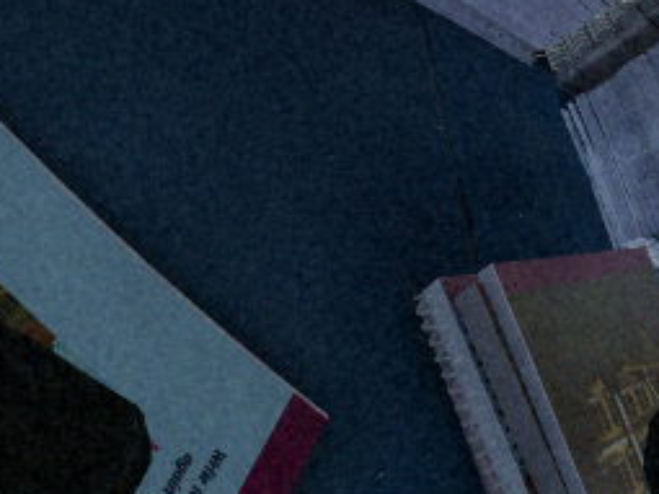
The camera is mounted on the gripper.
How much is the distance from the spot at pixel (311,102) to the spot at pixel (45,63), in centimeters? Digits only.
18.8
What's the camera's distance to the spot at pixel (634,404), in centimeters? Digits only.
32.9
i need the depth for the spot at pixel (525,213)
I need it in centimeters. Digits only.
49.8
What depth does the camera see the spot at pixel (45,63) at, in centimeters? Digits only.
30.5
